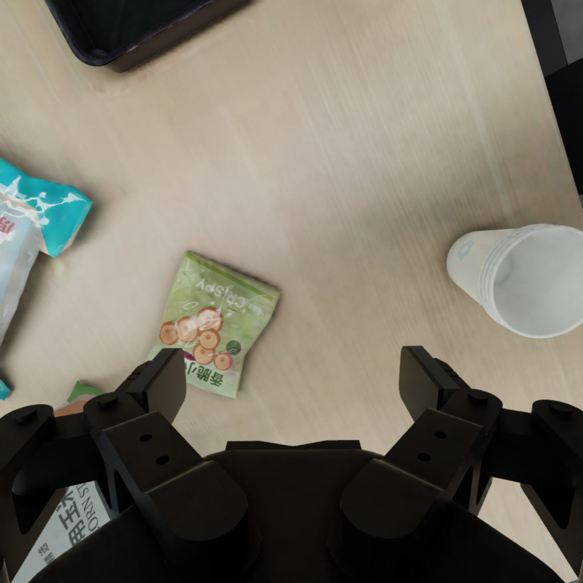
I need the approach-axis distance from the fingertips to the cup at (534, 263). (in mm) Digits only. 147
Distance the end effector must still advance to come level with the small green snack bag at (218, 298) (mm)? Digits only. 170
Does the TCP fall short of the spot at (344, 193) after 100 mm along its heading? (yes/no) Yes.
Would you say the spot at (344, 193) is left or right of the gripper? right
